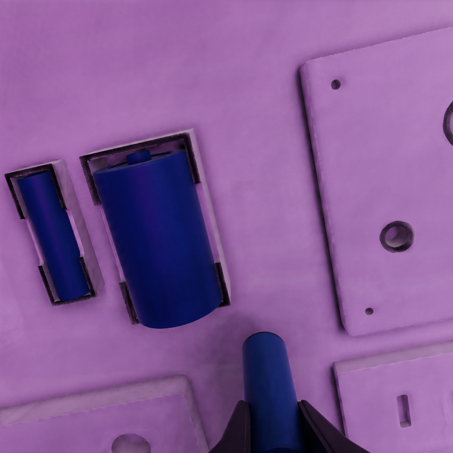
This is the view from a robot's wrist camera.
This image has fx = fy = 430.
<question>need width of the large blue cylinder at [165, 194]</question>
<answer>~3.2 centimetres.</answer>
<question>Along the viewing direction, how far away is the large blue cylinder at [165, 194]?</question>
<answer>~14.1 centimetres.</answer>
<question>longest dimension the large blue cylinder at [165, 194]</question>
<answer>~6.2 centimetres.</answer>
